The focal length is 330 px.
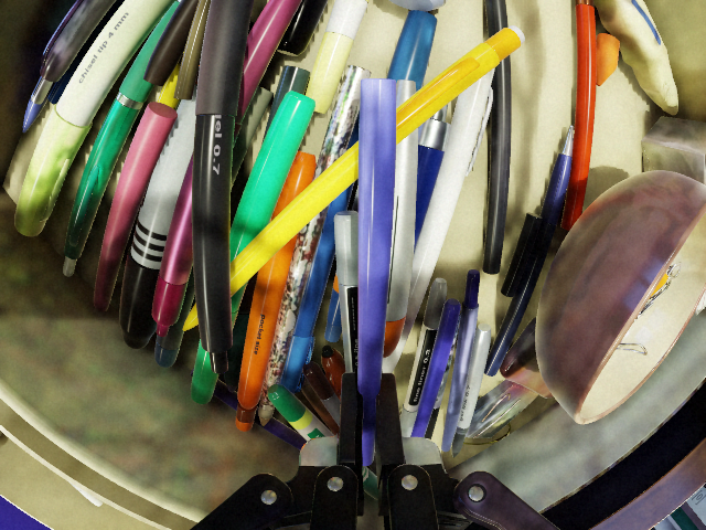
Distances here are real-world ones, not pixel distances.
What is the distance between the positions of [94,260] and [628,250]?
0.651 ft

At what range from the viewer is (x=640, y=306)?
65 mm

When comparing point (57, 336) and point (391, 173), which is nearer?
point (391, 173)

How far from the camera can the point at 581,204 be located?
11.6 cm

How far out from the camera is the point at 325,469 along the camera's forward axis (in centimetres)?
7.9

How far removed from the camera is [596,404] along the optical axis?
118 mm

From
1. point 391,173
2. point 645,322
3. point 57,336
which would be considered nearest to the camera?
point 391,173

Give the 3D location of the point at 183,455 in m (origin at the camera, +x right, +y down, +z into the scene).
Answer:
(-0.070, 0.079, 0.109)

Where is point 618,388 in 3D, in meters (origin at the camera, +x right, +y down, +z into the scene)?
(0.135, 0.063, 0.123)

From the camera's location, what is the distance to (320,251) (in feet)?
0.369

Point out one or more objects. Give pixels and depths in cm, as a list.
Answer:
- speckled pencil [286,314]: 11.7 cm
- orange-red cylinder [581,169]: 10.9 cm
- violet pen [370,145]: 6.8 cm
- highlighter [82,107]: 7.7 cm
- yellow pencil [241,265]: 9.4 cm
- gel pen [224,81]: 6.8 cm

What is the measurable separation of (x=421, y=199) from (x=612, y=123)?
4.15 inches

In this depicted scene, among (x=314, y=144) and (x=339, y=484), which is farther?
(x=314, y=144)

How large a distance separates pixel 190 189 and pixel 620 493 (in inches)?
21.61

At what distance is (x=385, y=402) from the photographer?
102 mm

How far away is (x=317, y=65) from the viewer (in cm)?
8.8

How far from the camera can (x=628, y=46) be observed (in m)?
0.082

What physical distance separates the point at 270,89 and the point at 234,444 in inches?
5.97
